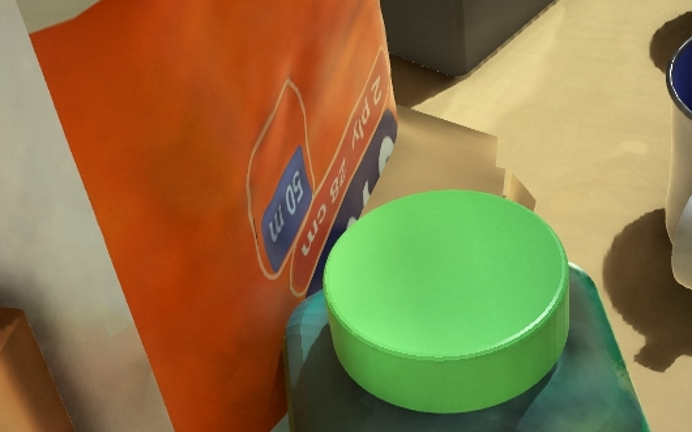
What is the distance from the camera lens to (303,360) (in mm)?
309

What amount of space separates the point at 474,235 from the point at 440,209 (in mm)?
13

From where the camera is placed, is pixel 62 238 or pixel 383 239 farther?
pixel 383 239

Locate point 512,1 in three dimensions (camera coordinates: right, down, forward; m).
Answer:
(0.093, -0.120, 0.680)

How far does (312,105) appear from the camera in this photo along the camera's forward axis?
33.0 cm

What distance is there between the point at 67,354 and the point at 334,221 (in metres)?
0.109

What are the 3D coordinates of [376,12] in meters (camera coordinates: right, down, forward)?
(0.010, -0.065, 0.387)

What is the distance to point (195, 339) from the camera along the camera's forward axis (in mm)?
296

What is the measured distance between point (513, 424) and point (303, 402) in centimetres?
5.4

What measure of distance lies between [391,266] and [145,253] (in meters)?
0.058

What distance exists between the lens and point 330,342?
30.5 cm

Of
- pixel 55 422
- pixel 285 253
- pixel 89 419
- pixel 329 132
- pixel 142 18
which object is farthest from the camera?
pixel 329 132

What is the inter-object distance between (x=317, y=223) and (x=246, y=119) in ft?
0.222

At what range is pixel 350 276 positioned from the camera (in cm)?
28.7

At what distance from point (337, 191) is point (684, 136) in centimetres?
20.2

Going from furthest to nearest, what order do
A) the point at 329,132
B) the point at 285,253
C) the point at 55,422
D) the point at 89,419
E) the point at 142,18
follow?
the point at 329,132 → the point at 285,253 → the point at 89,419 → the point at 55,422 → the point at 142,18

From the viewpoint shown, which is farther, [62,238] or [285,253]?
[285,253]

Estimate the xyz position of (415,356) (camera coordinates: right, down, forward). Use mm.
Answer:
(15, 31, 266)

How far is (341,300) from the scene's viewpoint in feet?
0.923

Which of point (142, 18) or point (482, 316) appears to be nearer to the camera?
point (142, 18)

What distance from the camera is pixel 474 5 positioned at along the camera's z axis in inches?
25.58

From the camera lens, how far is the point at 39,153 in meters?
0.243

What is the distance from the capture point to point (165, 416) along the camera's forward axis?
304 mm
